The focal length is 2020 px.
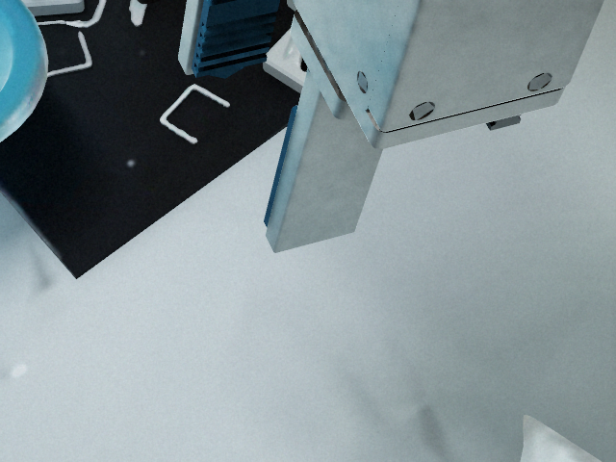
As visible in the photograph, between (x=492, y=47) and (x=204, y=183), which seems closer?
(x=492, y=47)

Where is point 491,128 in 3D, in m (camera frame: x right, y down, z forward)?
(0.038, -0.021, 0.416)

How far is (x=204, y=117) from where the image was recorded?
0.705 m

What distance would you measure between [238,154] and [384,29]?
0.317 meters

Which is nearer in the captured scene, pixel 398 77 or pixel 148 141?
pixel 398 77

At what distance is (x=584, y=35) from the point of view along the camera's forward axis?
399 mm

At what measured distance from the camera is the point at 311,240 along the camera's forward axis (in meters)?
0.503

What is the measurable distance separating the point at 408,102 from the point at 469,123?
0.069 feet

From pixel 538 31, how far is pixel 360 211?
11.9 cm

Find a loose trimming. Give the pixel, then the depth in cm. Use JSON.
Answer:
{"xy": [138, 19], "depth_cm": 72.5}

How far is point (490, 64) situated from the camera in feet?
1.289

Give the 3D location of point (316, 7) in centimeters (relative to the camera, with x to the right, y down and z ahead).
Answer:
(0.2, -4.5, 41.1)

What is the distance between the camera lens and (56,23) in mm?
726

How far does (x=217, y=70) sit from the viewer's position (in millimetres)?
527

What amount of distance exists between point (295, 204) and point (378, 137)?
0.286 ft

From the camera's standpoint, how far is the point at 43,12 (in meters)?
0.725

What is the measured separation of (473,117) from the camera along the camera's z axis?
1.335 ft

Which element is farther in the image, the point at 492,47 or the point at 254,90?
the point at 254,90
